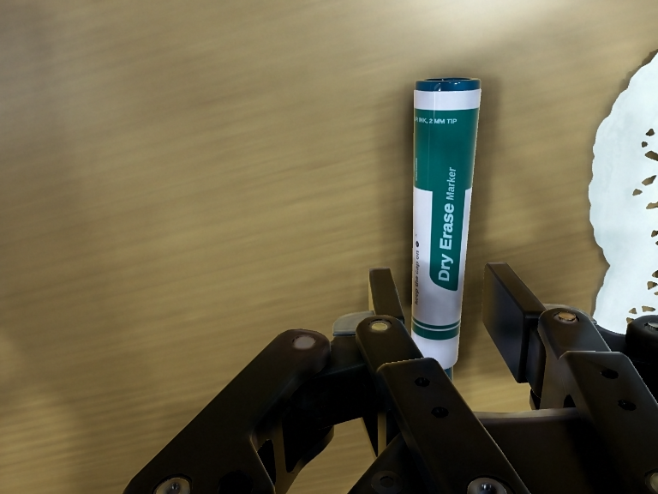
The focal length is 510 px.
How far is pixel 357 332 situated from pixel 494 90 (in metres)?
0.09

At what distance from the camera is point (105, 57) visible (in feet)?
0.53

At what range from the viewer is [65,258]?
0.18 m

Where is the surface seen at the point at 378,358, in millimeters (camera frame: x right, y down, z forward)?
(11, 24, 111)

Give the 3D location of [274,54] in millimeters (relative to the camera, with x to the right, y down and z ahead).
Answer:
(-17, -60, 159)

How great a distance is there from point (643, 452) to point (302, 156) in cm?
12.4

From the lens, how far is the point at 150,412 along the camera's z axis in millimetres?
207

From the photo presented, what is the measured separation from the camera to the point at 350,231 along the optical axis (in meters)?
0.18

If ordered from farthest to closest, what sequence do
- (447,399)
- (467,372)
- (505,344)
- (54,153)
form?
(467,372) → (54,153) → (505,344) → (447,399)

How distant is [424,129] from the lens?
0.494ft

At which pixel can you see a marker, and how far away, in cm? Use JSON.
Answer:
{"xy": [445, 195], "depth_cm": 15.4}

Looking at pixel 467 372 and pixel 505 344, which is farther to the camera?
pixel 467 372

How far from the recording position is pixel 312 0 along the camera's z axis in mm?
154

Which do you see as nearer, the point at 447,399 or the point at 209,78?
the point at 447,399

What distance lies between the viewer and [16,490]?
0.731 feet

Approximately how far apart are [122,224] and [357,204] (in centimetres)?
8.2

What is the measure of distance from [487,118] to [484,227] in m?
0.04

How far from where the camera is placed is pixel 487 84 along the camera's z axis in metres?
0.16
